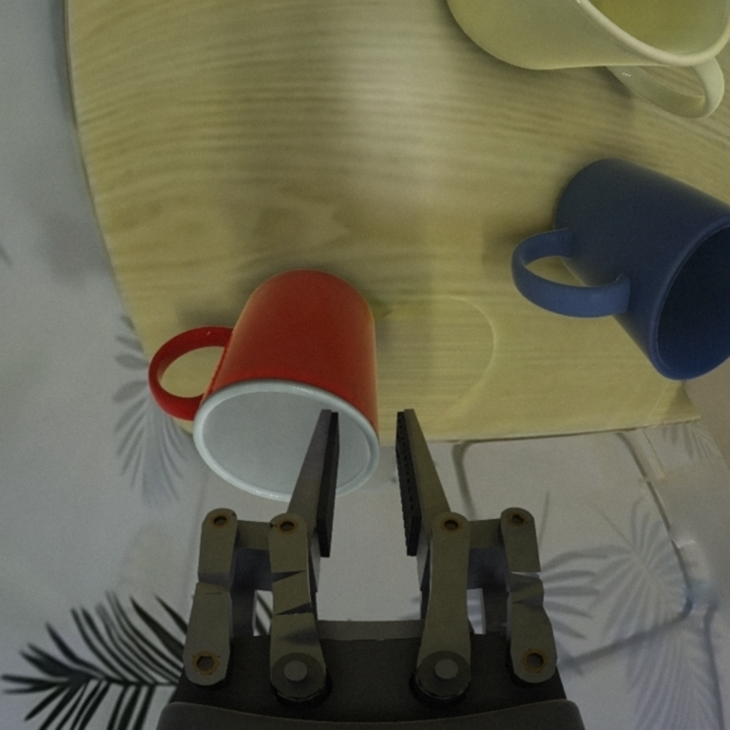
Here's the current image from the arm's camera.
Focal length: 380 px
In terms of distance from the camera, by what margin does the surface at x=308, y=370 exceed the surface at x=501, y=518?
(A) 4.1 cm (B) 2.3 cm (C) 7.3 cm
A

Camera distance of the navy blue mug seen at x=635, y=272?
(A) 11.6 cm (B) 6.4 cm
A

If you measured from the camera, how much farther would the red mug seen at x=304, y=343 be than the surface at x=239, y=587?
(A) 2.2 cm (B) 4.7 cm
B

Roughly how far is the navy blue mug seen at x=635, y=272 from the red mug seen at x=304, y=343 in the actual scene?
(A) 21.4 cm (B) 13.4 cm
B

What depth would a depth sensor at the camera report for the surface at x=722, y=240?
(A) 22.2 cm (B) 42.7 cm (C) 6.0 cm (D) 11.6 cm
D

